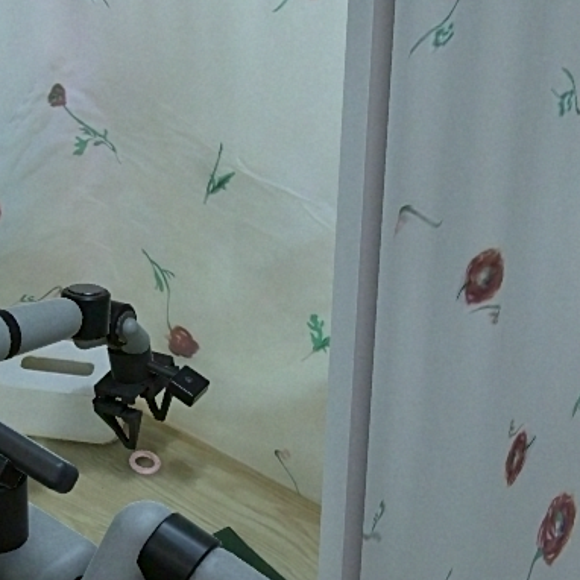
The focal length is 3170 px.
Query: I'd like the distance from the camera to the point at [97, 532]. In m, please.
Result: 4.15m.
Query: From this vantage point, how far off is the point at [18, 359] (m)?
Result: 4.30m.
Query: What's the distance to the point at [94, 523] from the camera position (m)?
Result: 4.16m.
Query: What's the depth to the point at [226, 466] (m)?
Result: 4.26m.
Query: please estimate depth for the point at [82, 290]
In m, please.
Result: 4.03m.
